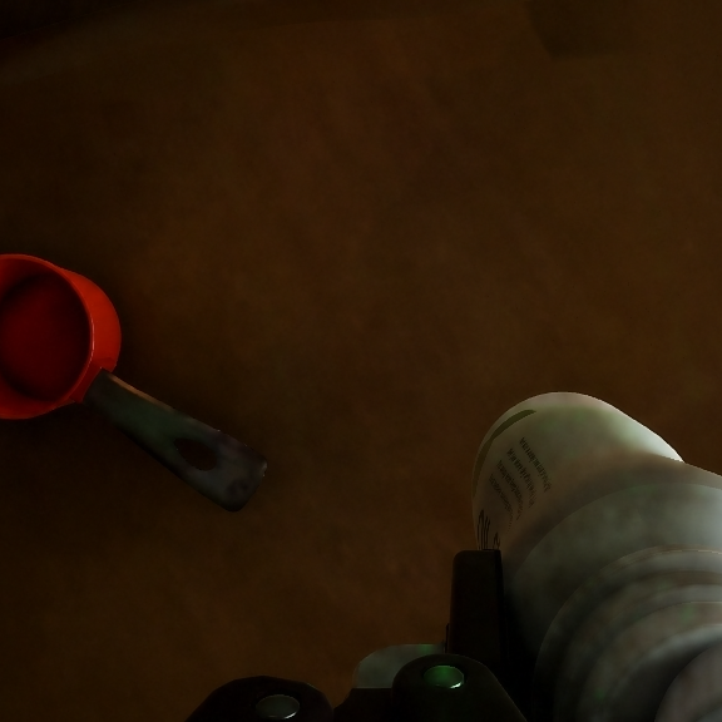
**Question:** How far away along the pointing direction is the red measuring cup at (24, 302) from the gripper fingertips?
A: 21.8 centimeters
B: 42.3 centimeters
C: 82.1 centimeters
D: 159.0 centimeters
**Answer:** A

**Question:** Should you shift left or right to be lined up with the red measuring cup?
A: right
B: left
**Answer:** B

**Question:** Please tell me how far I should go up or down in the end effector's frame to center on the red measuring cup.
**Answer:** Up 1.1 centimeters.

